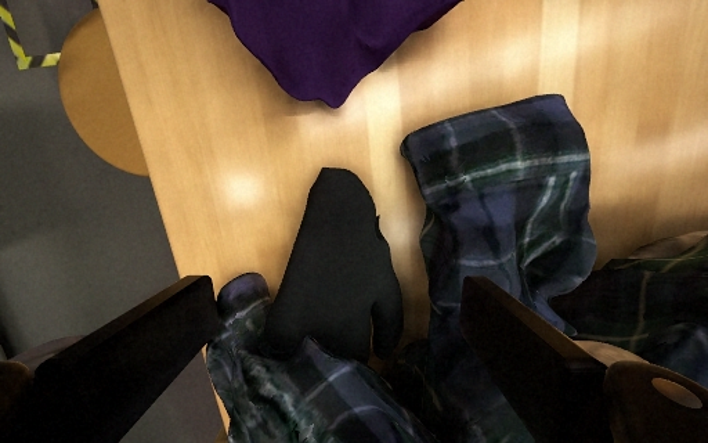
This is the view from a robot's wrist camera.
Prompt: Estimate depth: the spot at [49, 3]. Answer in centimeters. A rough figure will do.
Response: 102 cm

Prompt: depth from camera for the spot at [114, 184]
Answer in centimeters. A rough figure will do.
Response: 117 cm

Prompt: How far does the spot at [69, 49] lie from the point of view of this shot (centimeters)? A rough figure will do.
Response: 44 cm

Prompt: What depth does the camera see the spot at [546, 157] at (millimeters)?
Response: 126 mm

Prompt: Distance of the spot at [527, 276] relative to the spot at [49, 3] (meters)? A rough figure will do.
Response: 2.02 m

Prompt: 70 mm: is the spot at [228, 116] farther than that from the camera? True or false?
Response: true

